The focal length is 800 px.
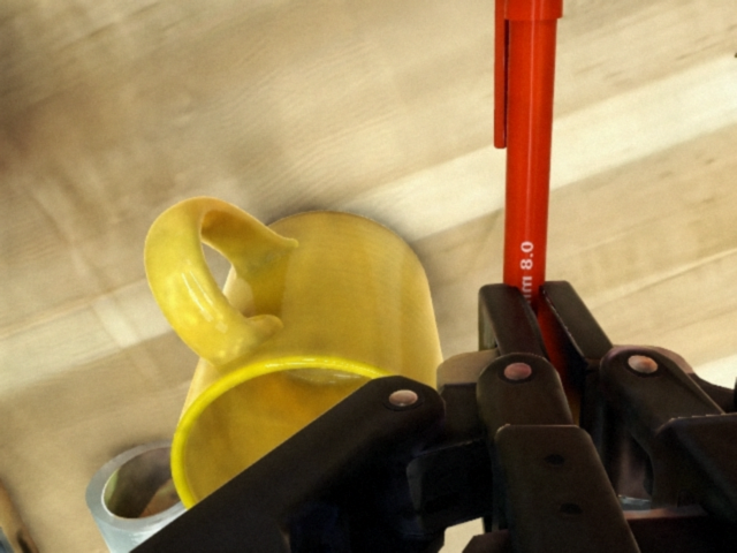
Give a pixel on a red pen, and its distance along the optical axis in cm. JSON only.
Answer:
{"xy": [527, 139], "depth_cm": 14.9}

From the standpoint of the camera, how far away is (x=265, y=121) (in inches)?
11.47

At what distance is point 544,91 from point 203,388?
133 millimetres

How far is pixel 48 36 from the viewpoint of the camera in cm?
27.5

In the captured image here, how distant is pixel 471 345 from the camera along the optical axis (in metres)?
0.342

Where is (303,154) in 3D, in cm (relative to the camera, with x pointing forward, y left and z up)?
(29.8, 2.4, 4.5)

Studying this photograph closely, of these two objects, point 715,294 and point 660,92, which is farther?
point 715,294

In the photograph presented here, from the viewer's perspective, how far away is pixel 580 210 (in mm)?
310

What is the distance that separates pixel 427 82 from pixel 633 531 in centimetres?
21.5

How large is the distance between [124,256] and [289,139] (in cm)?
8.3

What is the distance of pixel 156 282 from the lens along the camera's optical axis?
21.9cm

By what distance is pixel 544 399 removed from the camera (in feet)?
0.379

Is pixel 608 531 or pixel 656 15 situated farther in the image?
pixel 656 15

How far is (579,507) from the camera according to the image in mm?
86

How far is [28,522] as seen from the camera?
0.395 metres

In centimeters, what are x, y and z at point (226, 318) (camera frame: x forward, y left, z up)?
(22.0, 3.9, -1.1)

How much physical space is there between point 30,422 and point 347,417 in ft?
0.963

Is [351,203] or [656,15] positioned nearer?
[656,15]
